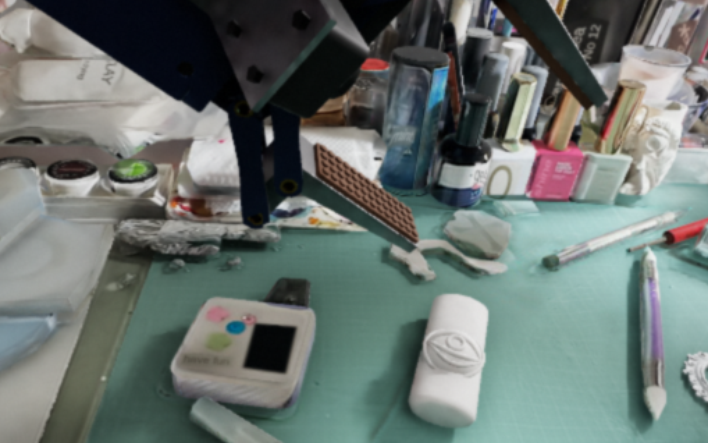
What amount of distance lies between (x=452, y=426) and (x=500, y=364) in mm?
47

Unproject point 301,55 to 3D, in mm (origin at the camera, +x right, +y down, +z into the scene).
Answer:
(-11, -35, 116)

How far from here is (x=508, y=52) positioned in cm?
41.0

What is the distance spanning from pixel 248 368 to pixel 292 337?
0.079 feet

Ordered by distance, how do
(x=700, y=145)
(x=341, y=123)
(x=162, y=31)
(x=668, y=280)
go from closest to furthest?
1. (x=162, y=31)
2. (x=668, y=280)
3. (x=341, y=123)
4. (x=700, y=145)

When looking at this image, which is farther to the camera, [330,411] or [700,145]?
[700,145]

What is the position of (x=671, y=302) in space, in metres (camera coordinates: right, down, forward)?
(0.171, 0.044, 0.294)

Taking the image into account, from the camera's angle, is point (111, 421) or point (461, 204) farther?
point (461, 204)

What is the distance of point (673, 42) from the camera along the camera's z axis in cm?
46.2

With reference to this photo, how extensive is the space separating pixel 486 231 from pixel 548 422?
0.427 ft

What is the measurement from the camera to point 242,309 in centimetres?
24.2

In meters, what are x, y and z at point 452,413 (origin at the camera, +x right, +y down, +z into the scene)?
(0.038, 0.074, 0.209)

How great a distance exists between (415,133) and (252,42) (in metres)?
0.23

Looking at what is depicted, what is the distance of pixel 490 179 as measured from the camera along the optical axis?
36.4 cm

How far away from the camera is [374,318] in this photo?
0.27 metres

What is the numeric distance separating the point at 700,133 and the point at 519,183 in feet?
0.59

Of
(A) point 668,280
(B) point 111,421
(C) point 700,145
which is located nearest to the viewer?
(B) point 111,421

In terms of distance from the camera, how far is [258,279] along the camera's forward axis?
282mm

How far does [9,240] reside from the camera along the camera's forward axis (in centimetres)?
26.3

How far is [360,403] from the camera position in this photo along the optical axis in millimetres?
224

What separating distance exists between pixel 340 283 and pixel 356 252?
2.9cm

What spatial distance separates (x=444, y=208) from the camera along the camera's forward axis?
1.160ft

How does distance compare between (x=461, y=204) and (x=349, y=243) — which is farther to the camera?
(x=461, y=204)
